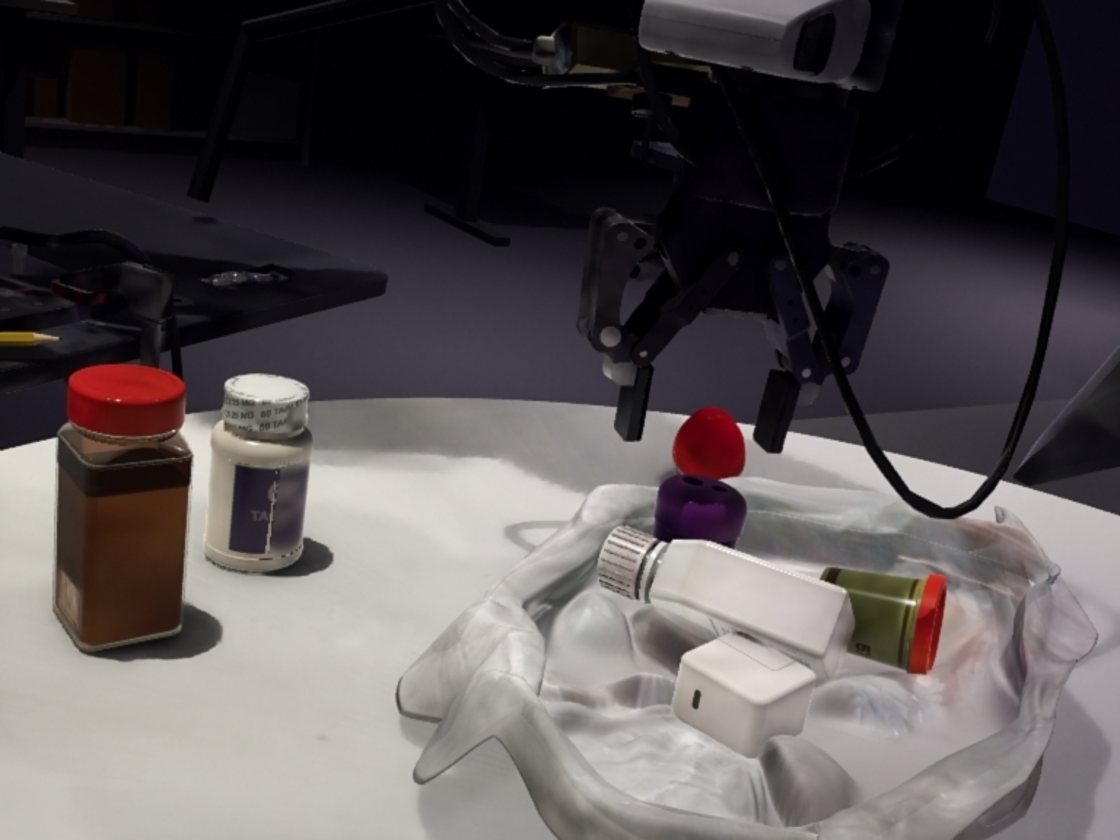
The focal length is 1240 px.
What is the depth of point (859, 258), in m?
0.57
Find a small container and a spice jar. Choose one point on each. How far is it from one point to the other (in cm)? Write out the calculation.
Small container: pixel (267, 481), depth ≈ 56.5 cm
Spice jar: pixel (133, 559), depth ≈ 49.2 cm
Offset in the image plane ≈ 4.5 cm
Depth offset = 56.5 − 49.2 = 7.3 cm
Straight-line distance = √(offset in the image plane² + depth offset²) = √(4.5² + 7.3²) = 8.6 cm
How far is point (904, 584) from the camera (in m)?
0.57
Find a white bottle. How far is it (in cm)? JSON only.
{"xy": [687, 582], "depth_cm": 54.5}
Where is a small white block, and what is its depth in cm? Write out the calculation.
Position in the image: (769, 696)
Opposite edges: (681, 658), (803, 728)
Span in pixels = √((803 − 681)² + (728 − 658)²) = 141 px
Physical span ≈ 6.0 cm
Distance from the camera = focal length × physical span ÷ span in pixels = 1240 × 6.0 ÷ 141 = 52.8 cm
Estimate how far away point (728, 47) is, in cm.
46.5
